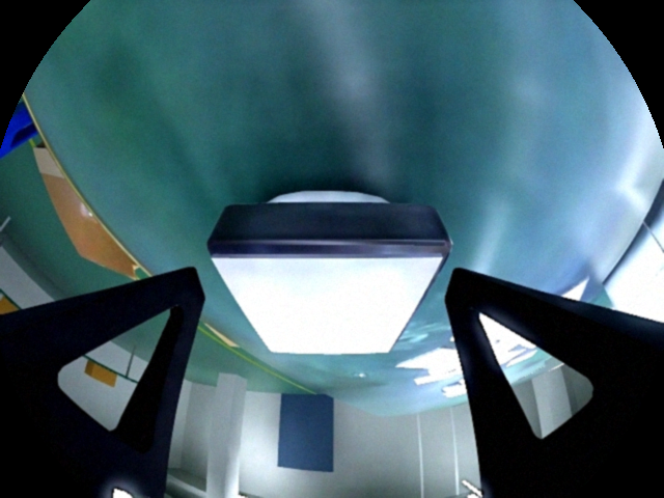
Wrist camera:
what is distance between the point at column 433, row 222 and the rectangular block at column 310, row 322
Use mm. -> 59
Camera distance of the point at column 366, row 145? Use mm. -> 77
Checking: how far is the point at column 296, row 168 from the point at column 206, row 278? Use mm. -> 98
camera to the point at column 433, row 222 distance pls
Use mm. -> 65
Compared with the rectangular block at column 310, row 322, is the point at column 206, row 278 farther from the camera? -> Yes
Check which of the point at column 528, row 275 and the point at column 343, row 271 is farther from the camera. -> point at column 528, row 275
